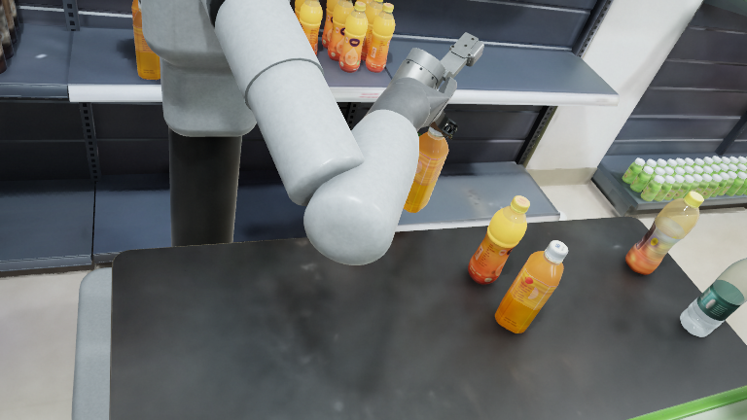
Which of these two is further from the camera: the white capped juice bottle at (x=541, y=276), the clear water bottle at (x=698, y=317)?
clear water bottle
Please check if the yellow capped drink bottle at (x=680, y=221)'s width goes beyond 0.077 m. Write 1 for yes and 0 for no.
0
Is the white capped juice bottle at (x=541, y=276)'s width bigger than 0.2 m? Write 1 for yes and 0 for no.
0
